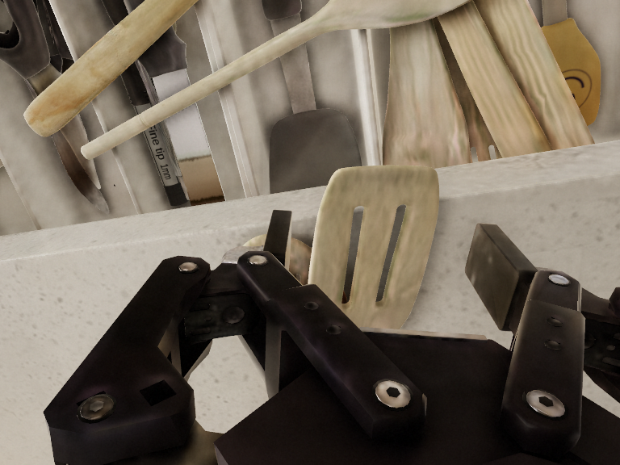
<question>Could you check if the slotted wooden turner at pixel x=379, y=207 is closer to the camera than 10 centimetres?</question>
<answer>Nope.</answer>
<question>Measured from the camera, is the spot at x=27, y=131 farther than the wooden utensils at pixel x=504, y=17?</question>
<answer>Yep.</answer>
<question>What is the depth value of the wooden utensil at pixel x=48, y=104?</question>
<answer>I'd say 30 centimetres.</answer>
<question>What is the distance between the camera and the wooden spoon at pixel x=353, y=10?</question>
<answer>Around 26 centimetres.</answer>
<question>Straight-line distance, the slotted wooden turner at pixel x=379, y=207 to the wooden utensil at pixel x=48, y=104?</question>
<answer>Around 25 centimetres.</answer>
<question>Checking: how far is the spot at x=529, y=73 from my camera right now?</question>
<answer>It's roughly 27 centimetres from the lens.</answer>
